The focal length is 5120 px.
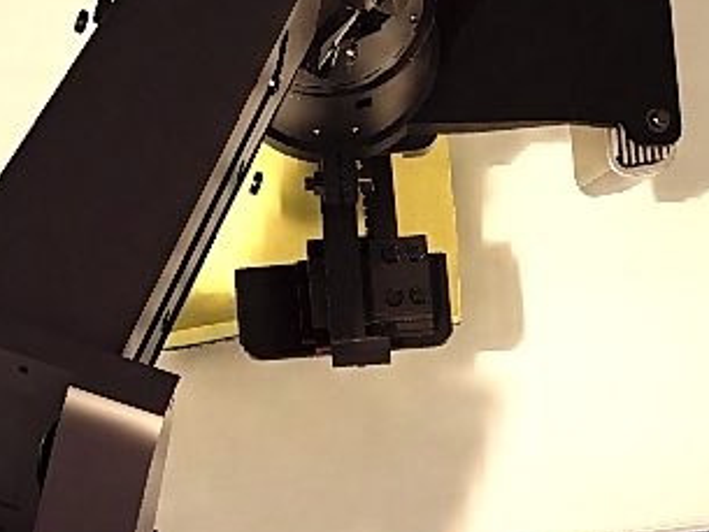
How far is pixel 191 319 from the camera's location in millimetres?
1590

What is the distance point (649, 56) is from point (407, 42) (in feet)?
0.329

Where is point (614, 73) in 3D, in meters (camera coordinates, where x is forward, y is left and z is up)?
(1.467, -0.075, 0.055)

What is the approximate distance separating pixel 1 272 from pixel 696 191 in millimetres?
516

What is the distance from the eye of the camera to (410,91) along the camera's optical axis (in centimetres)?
143.8

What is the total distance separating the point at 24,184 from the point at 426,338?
1.036 ft

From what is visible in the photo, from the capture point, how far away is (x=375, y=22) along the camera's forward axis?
136.1 centimetres

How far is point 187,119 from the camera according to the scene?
3.950 ft

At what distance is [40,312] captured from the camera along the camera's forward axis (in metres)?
1.147

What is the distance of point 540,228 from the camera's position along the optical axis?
1631 millimetres

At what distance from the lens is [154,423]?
3.678ft

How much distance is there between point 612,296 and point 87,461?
20.53 inches

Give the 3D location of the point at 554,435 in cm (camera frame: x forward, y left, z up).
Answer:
(161.2, -6.3, -5.3)

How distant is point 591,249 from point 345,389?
0.091m

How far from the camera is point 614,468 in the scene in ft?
5.280

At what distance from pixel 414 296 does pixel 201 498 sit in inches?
6.85

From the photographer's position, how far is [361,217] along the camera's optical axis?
1599 millimetres

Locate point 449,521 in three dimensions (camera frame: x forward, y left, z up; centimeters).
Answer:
(160.5, -3.0, -8.0)
